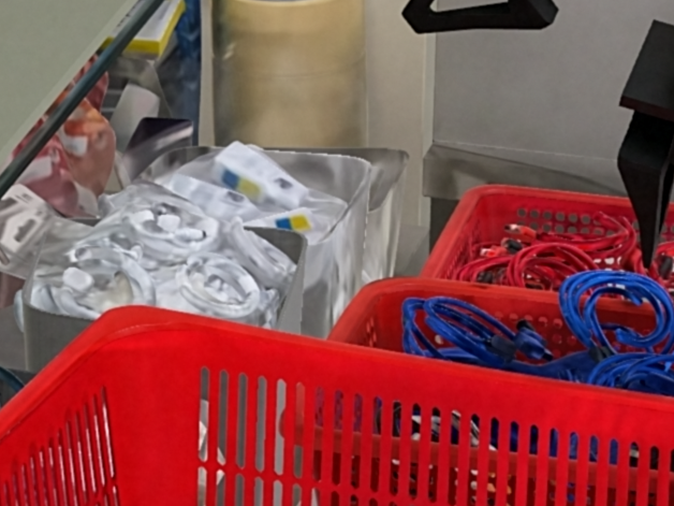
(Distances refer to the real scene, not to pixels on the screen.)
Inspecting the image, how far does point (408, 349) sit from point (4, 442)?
275 millimetres

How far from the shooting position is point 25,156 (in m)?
2.32

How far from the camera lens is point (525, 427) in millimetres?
2315

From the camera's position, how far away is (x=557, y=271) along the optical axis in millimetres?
2620

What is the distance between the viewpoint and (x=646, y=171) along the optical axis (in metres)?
2.22

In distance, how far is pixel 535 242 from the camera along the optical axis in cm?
262.7

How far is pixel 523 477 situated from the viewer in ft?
7.62

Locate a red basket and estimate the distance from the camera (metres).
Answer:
(150, 371), 2.367 metres

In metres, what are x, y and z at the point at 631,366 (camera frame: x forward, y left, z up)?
(2.411, -0.138, -0.053)

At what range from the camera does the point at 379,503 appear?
92.63 inches

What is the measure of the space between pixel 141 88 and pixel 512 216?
327 millimetres

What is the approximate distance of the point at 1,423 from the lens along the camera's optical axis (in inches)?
88.95

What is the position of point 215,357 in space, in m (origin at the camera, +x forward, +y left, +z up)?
(2.362, 0.056, -0.048)
